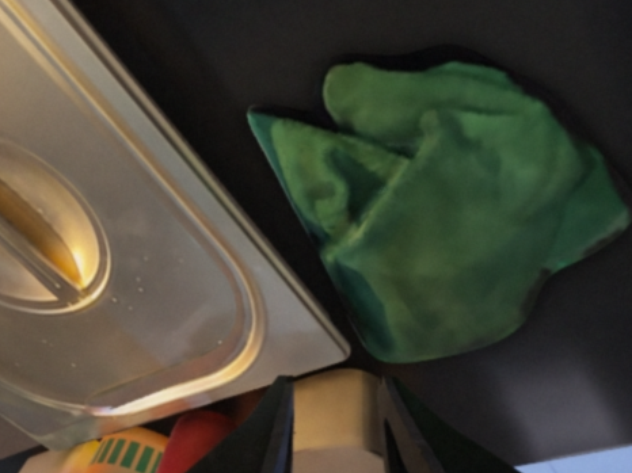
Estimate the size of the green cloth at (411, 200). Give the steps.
Real size ≈ 13.5 cm
Endpoints: (317, 249), (573, 118)
Size in the image = √((573 − 317)² + (249 − 118)²) = 288 px
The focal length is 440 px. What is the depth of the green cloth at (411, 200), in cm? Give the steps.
Depth = focal length × real size ÷ size in the image = 440 × 13.5 ÷ 288 = 20.6 cm
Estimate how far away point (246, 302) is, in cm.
24.9
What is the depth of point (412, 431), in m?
0.099
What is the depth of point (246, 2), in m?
0.185
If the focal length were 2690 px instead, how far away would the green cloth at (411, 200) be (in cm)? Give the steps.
Depth = focal length × real size ÷ size in the image = 2690 × 13.5 ÷ 288 = 126.1 cm
